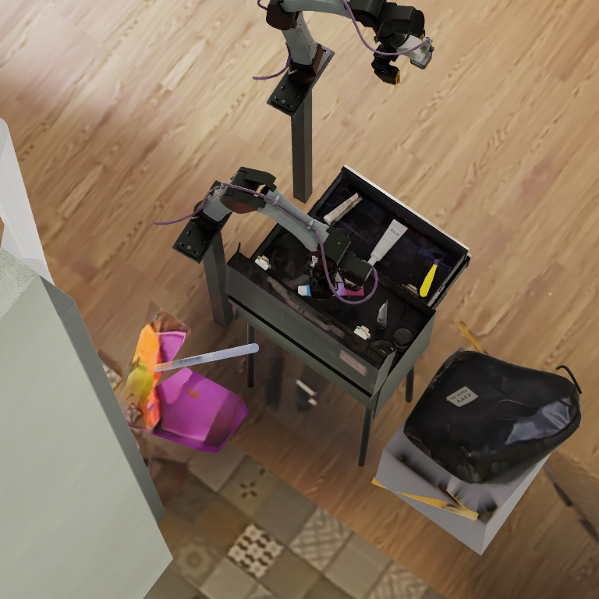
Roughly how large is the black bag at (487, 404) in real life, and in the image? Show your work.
Actual span ≈ 37.1 cm
Edge pixels: (439, 368), (551, 452)
Apparent span = √((551 − 439)² + (452 − 368)²) = 140 px
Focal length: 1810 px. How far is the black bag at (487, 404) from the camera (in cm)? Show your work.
Depth = focal length × actual span ÷ apparent span = 1810 × 37.1 ÷ 140 = 479.6 cm
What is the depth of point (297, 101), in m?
4.627
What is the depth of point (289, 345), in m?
4.622
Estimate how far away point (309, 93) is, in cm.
465.6
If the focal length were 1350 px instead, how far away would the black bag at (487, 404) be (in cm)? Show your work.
Depth = focal length × actual span ÷ apparent span = 1350 × 37.1 ÷ 140 = 357.8 cm
